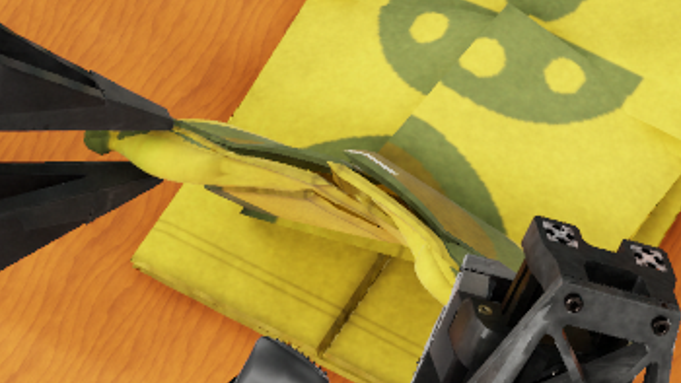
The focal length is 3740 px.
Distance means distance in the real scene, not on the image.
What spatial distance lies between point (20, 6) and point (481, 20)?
0.602ft

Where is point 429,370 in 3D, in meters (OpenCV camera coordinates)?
(0.028, 0.057, 1.199)

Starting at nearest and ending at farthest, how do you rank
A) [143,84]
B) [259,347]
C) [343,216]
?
[259,347], [343,216], [143,84]

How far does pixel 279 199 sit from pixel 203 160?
0.132ft

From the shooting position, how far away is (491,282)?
1199 millimetres

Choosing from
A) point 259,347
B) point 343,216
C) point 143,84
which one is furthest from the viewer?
point 143,84

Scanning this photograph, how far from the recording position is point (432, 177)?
1.300 metres

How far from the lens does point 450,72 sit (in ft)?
4.333

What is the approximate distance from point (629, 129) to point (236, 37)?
0.160 metres

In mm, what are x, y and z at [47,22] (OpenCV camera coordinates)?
(-109, -63, 1402)

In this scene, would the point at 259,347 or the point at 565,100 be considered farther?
the point at 565,100

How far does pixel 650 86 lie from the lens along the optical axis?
1.324 m

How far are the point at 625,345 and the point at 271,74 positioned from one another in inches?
9.90

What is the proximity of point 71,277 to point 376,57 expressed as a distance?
0.135 meters

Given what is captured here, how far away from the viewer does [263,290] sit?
1323 mm

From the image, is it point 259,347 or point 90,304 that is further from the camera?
point 90,304

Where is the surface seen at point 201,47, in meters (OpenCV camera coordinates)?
(-0.051, -0.053, 1.386)

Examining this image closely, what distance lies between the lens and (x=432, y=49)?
4.386ft

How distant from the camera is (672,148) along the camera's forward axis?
1317mm

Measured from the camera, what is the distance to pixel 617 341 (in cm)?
114.5

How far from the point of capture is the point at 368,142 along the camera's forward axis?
4.323ft

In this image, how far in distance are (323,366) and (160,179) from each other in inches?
3.80
